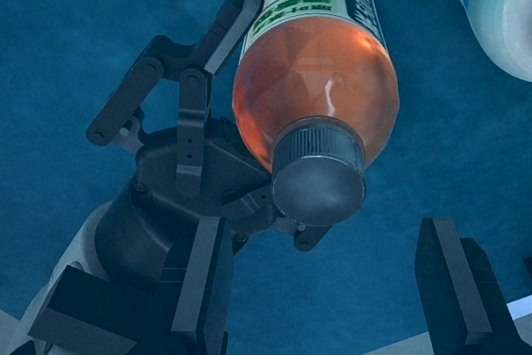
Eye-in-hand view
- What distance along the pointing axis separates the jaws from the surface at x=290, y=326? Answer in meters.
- 0.216 m forward.
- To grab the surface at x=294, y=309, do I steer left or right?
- Confirmed: left.
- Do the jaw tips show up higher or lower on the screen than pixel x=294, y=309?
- In the picture, the jaw tips appear higher than pixel x=294, y=309.
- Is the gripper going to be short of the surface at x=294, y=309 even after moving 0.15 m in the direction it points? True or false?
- True.
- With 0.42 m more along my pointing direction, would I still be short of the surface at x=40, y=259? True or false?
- False.
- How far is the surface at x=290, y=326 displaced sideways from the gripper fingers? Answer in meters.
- Something like 0.020 m left.
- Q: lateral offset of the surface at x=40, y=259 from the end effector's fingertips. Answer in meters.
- Probably 0.235 m left.
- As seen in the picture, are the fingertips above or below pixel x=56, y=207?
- In the picture, the fingertips are below pixel x=56, y=207.
